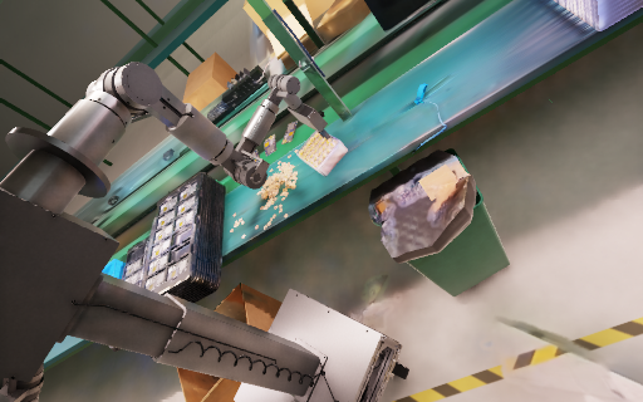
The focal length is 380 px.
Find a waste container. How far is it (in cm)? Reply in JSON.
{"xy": [441, 220], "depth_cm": 117.7}
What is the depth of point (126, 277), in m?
1.960
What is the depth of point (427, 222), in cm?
122.6
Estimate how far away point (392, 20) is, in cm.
162.7
